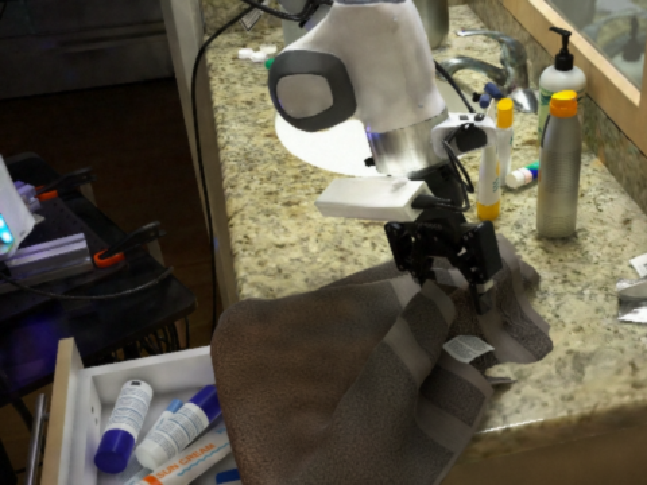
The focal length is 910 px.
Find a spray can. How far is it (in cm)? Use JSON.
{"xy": [560, 170], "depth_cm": 112.4}
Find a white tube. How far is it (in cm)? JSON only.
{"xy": [159, 454], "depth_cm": 101.8}
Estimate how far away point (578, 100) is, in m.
1.319
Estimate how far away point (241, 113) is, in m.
1.513
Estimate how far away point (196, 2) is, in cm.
176.9
